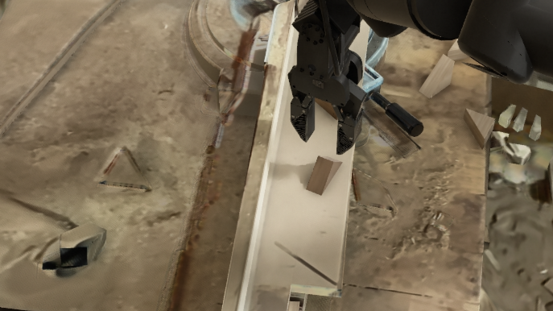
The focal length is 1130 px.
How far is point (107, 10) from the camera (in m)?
1.840
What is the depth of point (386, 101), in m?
1.740
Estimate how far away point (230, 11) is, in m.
1.842
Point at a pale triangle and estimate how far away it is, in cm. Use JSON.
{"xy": [479, 125], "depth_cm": 174.8}
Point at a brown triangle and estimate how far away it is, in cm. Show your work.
Pixel: (316, 181)
Edge pixels: (316, 194), (330, 157)
Size in pixels = √((330 − 316)² + (194 − 157)²) = 40 px
True size ≈ 5.7 cm
Distance from the camera = focal length × true size / size in pixels = 1130 × 5.7 / 40 = 161.0 cm
